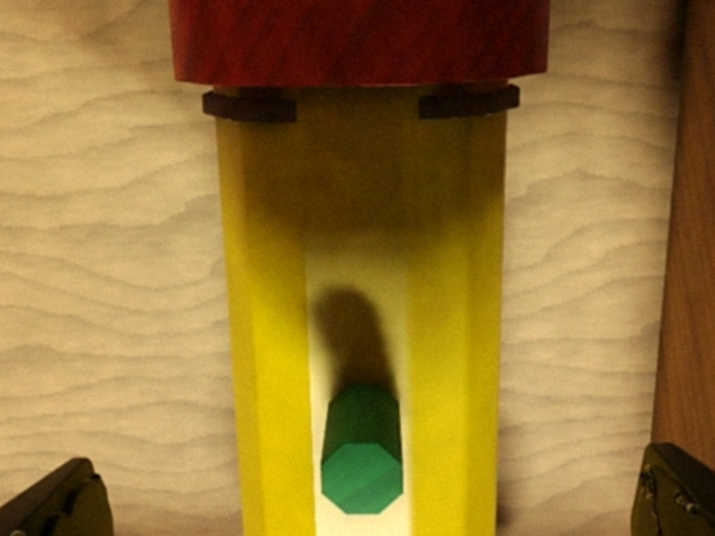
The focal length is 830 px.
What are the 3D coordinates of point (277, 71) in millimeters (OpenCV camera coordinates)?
(-10, -23, 98)

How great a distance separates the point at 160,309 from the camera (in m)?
0.160

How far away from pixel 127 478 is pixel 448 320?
0.091m

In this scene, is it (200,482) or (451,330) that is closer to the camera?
(451,330)

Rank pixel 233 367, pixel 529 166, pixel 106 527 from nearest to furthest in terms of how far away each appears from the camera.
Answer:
pixel 106 527 < pixel 233 367 < pixel 529 166

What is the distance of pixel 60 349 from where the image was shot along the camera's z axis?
0.163 m

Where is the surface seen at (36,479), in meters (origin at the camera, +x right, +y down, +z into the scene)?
(-0.067, 0.044, 0.172)

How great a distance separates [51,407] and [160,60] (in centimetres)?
7.4

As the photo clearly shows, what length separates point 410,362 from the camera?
11.4 centimetres

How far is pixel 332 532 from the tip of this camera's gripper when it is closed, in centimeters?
2.7

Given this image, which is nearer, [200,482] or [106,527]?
[106,527]

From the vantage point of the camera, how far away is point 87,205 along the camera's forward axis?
0.155 meters

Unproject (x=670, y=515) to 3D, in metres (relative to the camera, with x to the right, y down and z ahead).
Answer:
(0.032, 0.025, 0.083)

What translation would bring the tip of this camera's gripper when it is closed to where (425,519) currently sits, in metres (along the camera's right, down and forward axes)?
(0.009, 0.009, 0.024)

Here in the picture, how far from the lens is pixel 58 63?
0.485 ft

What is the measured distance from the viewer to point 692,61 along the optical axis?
141 mm

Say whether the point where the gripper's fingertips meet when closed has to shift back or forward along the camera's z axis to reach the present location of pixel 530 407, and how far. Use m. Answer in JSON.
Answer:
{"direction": "forward", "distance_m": 0.067}

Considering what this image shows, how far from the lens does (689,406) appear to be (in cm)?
14.4

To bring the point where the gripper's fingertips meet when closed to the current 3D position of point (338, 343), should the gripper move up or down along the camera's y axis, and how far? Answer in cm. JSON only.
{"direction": "up", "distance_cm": 1.7}

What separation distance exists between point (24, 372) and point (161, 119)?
0.059 metres

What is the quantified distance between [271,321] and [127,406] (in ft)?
0.212

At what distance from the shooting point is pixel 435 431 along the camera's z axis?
11.8 centimetres

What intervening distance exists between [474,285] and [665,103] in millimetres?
59

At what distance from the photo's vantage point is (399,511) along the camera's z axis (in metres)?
0.120

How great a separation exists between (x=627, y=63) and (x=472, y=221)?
5.5cm

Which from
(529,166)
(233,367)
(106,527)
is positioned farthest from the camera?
(529,166)

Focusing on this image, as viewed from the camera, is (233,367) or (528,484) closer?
(233,367)
